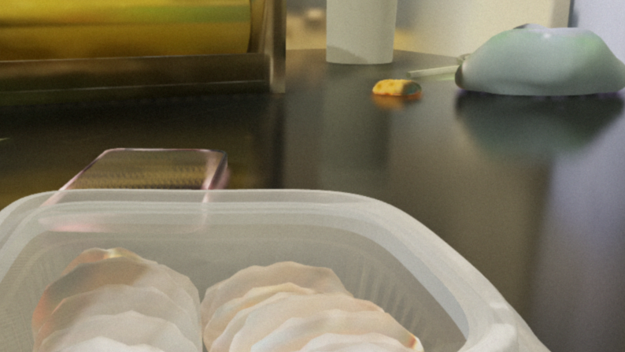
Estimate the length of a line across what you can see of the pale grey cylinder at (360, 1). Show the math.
Real size ≈ 10.4 cm
Edges: (326, 1), (397, 2)
Apparent size = √((397 - 326)² + (2 - 1)²) = 71 px
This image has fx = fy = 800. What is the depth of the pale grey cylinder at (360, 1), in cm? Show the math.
Distance from the camera = focal length × real size / apparent size = 800 × 10.4 / 71 = 117.2 cm
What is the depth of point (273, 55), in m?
0.847
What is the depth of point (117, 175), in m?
0.450
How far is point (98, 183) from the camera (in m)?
0.430
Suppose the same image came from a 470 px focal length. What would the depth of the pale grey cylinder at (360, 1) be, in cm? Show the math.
Distance from the camera = focal length × real size / apparent size = 470 × 10.4 / 71 = 68.8 cm
